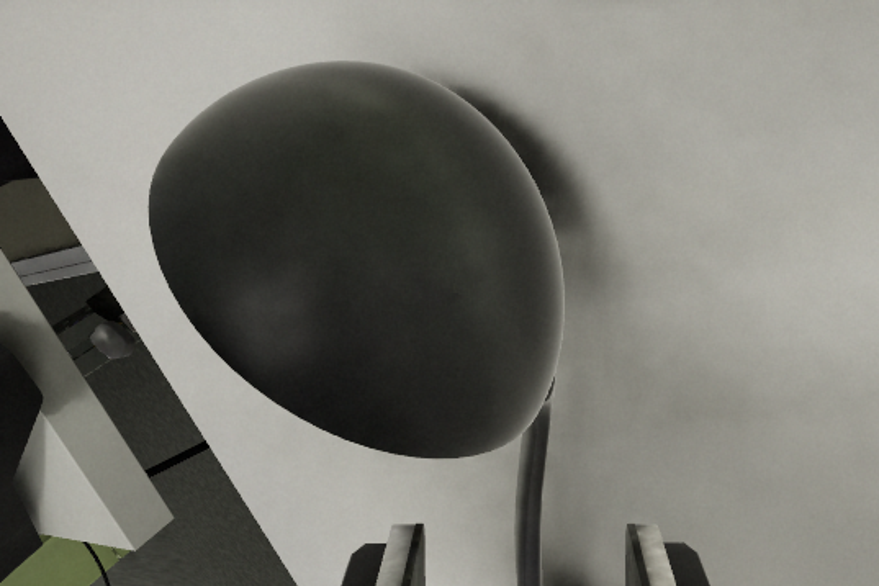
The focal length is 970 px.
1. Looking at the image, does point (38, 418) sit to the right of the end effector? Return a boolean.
false
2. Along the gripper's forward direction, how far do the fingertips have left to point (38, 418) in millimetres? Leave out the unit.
213
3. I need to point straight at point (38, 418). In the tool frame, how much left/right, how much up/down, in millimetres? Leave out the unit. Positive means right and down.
[-211, 40]
